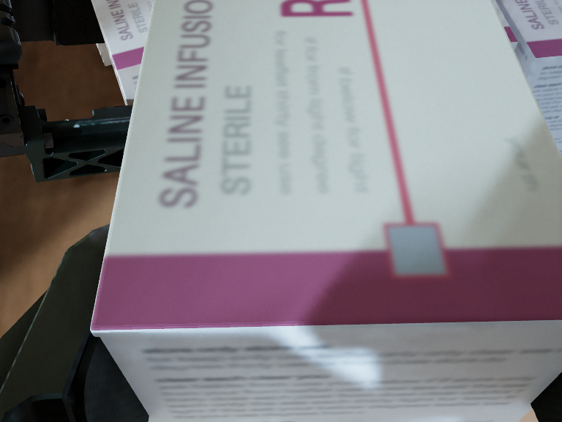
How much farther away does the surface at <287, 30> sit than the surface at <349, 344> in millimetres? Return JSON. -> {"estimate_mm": 29}
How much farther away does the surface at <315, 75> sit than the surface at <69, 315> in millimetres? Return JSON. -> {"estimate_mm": 24}
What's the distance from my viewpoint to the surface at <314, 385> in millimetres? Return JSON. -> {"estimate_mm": 78}
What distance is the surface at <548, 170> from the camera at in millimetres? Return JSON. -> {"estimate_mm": 77}
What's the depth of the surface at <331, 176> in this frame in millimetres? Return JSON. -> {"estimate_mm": 76}
